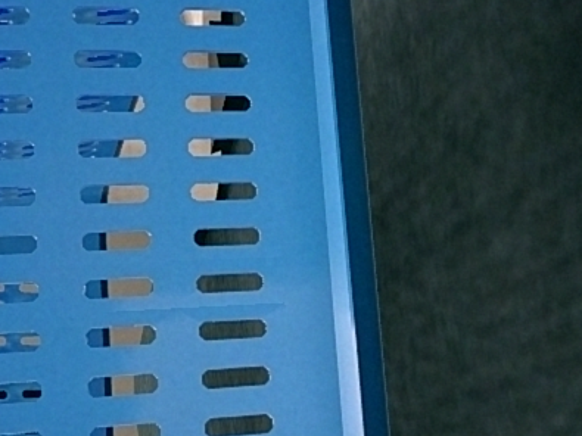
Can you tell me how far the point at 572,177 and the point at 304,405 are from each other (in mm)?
122

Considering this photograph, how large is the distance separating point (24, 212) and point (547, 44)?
148 mm

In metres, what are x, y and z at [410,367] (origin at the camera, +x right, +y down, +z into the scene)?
(0.040, 0.051, 0.365)

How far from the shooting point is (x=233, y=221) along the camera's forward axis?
17.0cm

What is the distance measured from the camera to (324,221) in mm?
172

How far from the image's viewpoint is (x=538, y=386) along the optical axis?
0.279 metres

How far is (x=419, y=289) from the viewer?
1.161 ft

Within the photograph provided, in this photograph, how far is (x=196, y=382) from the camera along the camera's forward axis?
16.2 cm

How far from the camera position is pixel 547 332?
27.3 centimetres

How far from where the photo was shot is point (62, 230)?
0.167 m

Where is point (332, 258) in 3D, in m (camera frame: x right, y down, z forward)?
(0.006, 0.006, 0.168)

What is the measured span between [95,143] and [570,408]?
0.718 ft

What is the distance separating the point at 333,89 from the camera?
0.157m

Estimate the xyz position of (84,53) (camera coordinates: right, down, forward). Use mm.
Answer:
(-60, -48, 335)

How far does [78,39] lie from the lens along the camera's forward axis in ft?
0.579

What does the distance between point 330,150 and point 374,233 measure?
0.224 m

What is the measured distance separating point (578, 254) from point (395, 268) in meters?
0.121

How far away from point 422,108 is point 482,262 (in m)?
0.060
